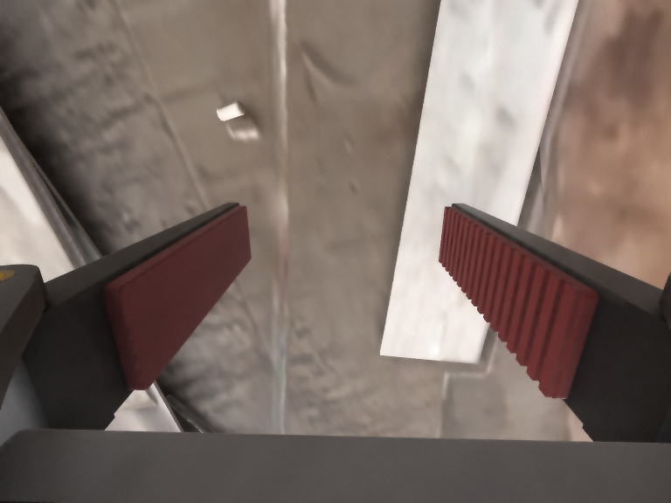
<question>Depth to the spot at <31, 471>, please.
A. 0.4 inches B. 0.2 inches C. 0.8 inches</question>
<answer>C.</answer>
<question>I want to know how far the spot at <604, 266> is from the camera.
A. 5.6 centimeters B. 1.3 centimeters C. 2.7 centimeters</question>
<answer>A.</answer>
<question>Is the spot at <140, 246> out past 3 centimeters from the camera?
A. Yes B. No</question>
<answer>A.</answer>
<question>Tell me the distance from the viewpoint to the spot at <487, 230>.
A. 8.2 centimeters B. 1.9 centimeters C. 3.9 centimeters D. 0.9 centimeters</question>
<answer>A.</answer>
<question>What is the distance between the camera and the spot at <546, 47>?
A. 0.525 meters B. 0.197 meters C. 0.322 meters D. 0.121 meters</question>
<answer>D.</answer>
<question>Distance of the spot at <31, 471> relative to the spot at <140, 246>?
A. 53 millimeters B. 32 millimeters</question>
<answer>A.</answer>
